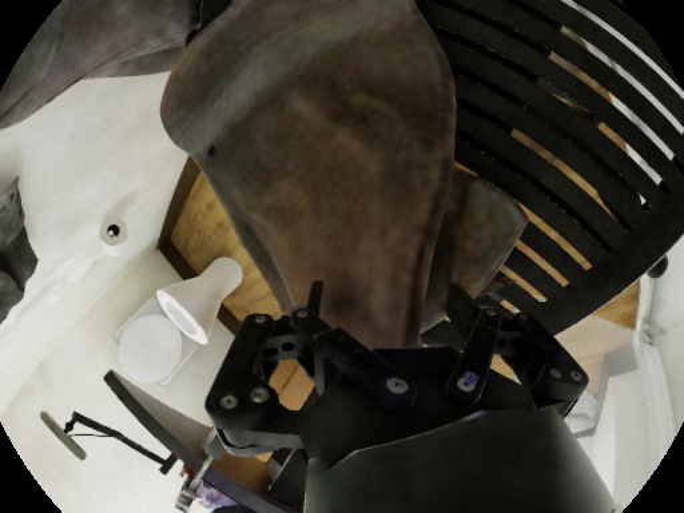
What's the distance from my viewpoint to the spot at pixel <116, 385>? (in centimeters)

21.7 cm.

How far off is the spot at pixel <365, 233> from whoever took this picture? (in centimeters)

14.6 cm.

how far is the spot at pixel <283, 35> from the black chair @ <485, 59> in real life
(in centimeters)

14.8 cm.

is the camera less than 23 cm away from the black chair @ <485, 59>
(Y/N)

Y.

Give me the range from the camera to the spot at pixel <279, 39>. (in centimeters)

14.6 cm.

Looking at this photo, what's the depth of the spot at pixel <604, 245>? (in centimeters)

13.6 cm.

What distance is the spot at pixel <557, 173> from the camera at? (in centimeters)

14.1 cm.

